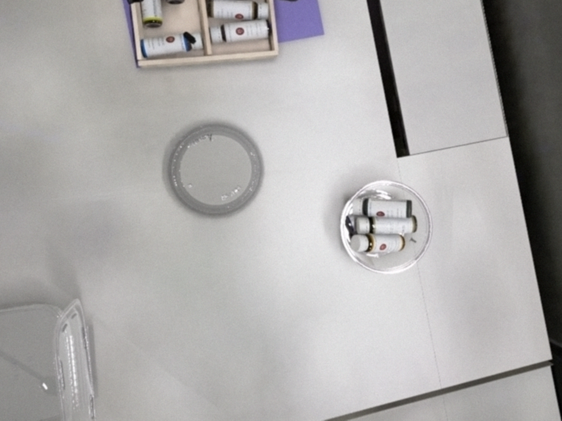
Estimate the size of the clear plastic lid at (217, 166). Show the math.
Actual size ≈ 13.3 cm
Opposite edges: (178, 206), (251, 133)
Size in pixels = √((251 − 178)² + (206 − 133)²) = 103 px
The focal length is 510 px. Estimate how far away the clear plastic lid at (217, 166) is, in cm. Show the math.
Distance from the camera = focal length × actual size ÷ size in pixels = 510 × 13.3 ÷ 103 = 65.9 cm
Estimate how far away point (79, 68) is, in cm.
66.8
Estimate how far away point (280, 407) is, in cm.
69.0
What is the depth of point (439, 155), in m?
0.738
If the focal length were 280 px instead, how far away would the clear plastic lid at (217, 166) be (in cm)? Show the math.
Distance from the camera = focal length × actual size ÷ size in pixels = 280 × 13.3 ÷ 103 = 36.2 cm
